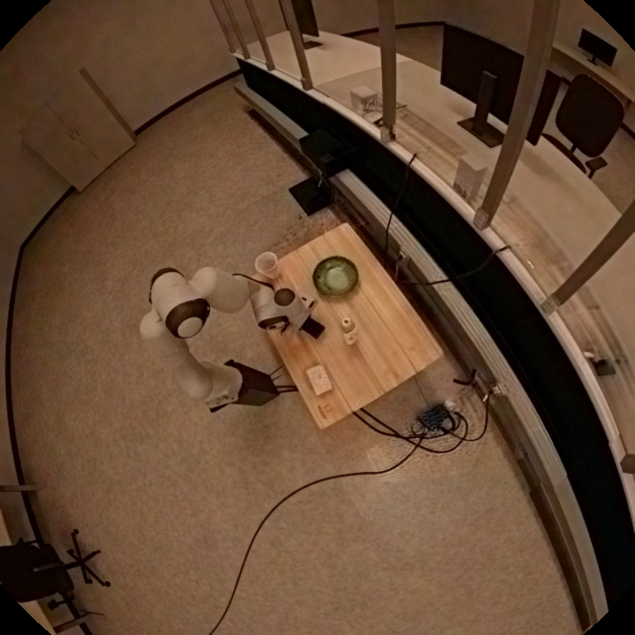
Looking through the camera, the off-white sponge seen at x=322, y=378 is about 1.1 m away.
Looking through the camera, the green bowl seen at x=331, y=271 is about 1.3 m away.
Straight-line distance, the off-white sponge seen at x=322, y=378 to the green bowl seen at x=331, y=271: 0.5 m.
